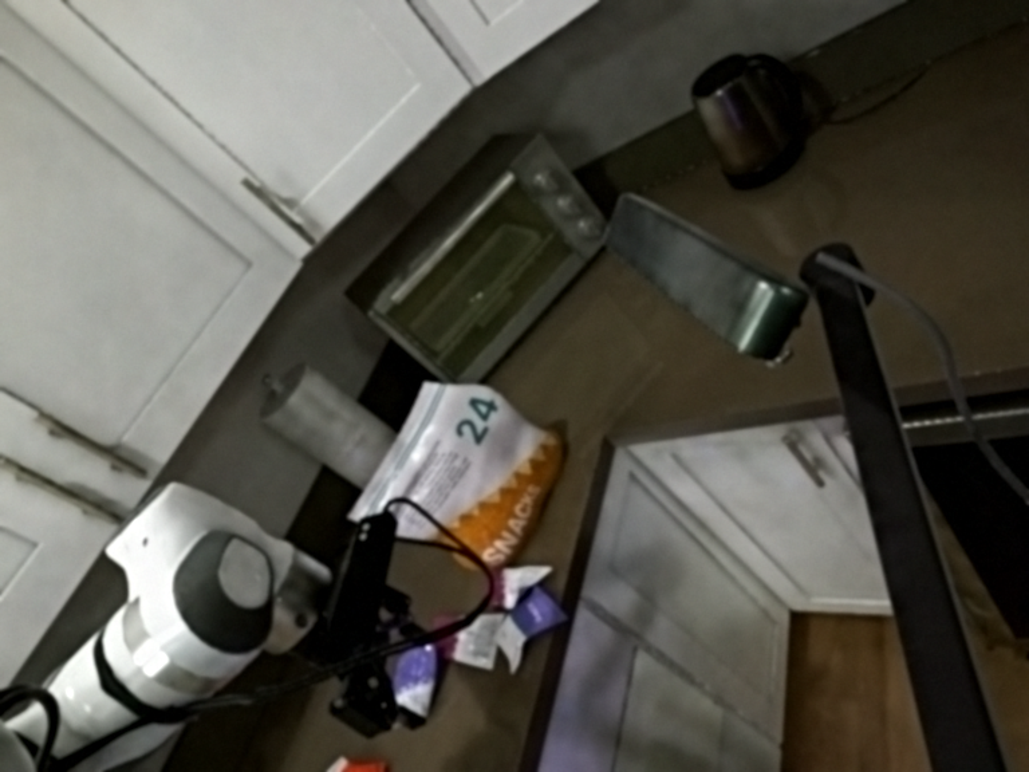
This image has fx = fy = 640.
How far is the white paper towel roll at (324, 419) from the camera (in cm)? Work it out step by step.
Physical span ≈ 12.5 cm
Edges: (304, 449), (343, 392)
Span in the image = √((343 − 304)² + (449 − 392)²) = 69 px
Depth = focal length × physical span ÷ span in the image = 640 × 12.5 ÷ 69 = 115.9 cm
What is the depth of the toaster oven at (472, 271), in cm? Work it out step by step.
Physical span ≈ 47.7 cm
Edges: (401, 346), (569, 171)
Span in the image = √((569 − 401)² + (346 − 171)²) = 243 px
Depth = focal length × physical span ÷ span in the image = 640 × 47.7 ÷ 243 = 125.6 cm
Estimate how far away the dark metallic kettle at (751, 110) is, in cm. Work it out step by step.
Physical span ≈ 22.2 cm
Edges: (726, 56), (781, 175)
Span in the image = √((781 − 726)² + (175 − 56)²) = 131 px
Depth = focal length × physical span ÷ span in the image = 640 × 22.2 ÷ 131 = 108.5 cm
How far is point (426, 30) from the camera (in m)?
0.952
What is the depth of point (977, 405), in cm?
76.6
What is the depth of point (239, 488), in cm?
121.2
